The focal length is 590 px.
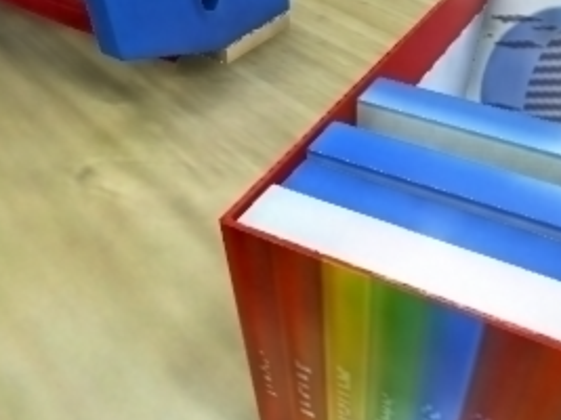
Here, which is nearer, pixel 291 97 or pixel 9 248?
pixel 9 248

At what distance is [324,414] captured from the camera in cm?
14.3

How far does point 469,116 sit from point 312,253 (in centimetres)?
6.1

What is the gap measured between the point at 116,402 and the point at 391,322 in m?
0.125

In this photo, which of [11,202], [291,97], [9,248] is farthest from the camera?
[291,97]

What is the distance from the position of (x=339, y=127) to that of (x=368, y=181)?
0.062ft

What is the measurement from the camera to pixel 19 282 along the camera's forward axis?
244 mm

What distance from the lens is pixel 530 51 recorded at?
0.760ft

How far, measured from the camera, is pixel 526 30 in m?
0.230

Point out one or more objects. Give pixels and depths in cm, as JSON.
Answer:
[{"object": "small book", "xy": [368, 150], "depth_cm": 13.2}, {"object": "long colourful box", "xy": [398, 379], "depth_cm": 11.6}]

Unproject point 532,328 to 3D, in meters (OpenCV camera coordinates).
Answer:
(0.042, 0.019, 0.091)

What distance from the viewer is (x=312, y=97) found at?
336mm

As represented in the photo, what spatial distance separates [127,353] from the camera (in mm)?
213

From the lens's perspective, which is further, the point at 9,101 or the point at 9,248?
the point at 9,101

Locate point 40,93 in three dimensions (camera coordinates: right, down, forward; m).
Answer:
(-0.130, -0.064, 0.355)

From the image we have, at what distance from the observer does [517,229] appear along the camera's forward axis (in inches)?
4.42

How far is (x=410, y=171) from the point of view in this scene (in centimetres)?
12.5

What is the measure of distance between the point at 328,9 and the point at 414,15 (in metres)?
0.061
